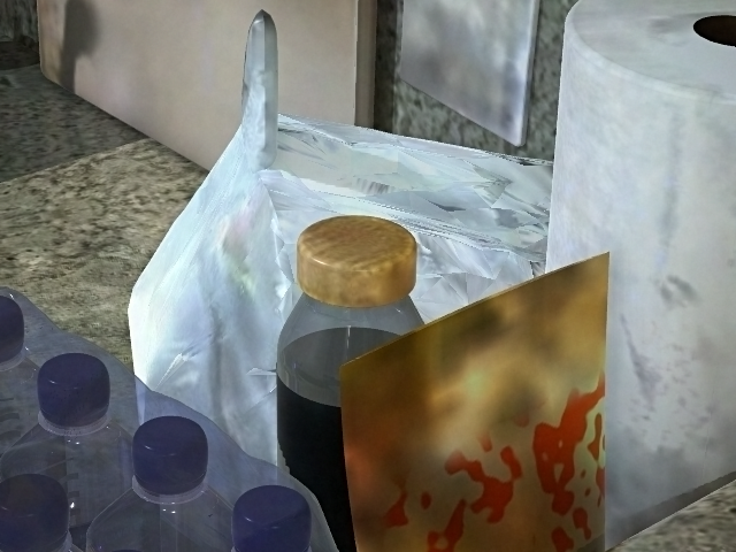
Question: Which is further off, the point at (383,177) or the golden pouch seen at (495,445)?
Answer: The point at (383,177)

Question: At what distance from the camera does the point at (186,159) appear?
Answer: 143.3cm

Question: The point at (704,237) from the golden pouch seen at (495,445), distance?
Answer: 13.4cm

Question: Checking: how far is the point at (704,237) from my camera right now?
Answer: 87.2cm

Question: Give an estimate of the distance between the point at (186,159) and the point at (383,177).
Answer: 43.7cm

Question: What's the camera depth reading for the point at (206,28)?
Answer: 136.0cm

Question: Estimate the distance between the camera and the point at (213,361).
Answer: 96.0cm

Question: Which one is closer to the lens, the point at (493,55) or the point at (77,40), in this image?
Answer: The point at (493,55)

